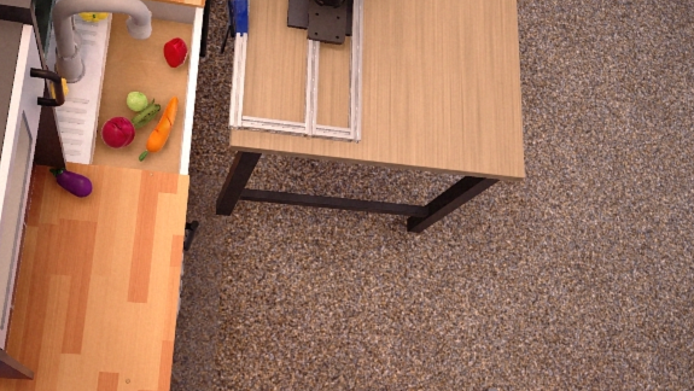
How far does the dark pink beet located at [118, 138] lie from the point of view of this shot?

1.35 m.

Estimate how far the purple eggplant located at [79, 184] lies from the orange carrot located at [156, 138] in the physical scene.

0.18 m.

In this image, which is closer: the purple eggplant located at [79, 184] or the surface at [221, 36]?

The purple eggplant located at [79, 184].

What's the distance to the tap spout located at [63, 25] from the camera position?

1.16 m.

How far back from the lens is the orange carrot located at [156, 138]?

1.39 m.

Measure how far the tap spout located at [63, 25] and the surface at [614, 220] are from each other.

1.54 m.

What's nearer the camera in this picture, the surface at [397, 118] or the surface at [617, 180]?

The surface at [397, 118].

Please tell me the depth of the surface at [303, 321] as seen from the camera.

1.86 m.

